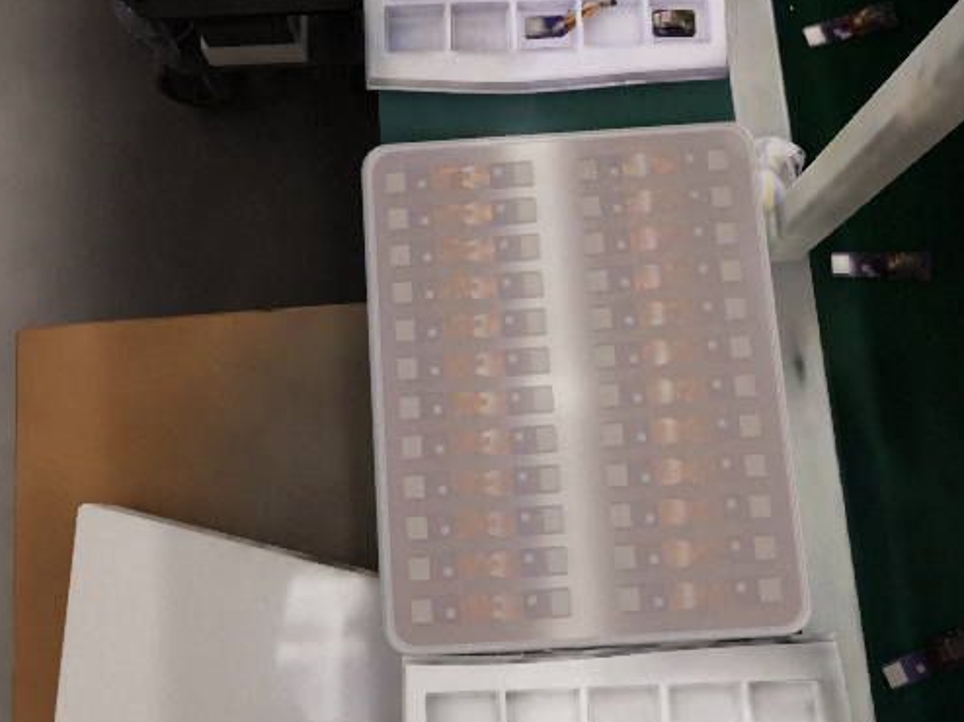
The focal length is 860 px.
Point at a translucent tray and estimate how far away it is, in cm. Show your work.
Location: (652, 340)
Edges: (571, 133), (599, 643)
Size in pixels = sqrt((599 - 571)^2 + (643 - 133)^2) = 511 px
Actual size ≈ 39.9 cm
Distance from the camera = focal length * actual size / size in pixels = 860 * 39.9 / 511 = 67.2 cm
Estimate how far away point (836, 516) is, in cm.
72.1
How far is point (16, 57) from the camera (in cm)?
163.1
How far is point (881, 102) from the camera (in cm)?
51.7
